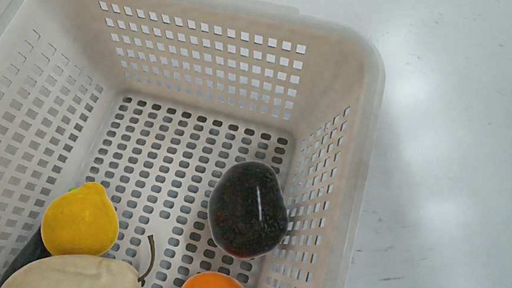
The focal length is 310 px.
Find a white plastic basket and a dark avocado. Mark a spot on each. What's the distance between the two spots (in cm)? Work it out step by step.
White plastic basket: at (58, 1), depth ~ 23.8 cm
Dark avocado: at (240, 217), depth ~ 21.1 cm
Gap in the image plane ~ 20.9 cm
Depth gap = 23.8 - 21.1 = 2.7 cm
Straight-line distance = sqrt(gap in the image plane**2 + depth gap**2) = sqrt(20.9**2 + 2.7**2) = 21.1 cm
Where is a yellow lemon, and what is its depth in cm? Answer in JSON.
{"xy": [97, 223], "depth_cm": 22.7}
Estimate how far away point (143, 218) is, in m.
0.28
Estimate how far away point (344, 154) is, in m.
0.18
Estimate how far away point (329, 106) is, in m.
0.23
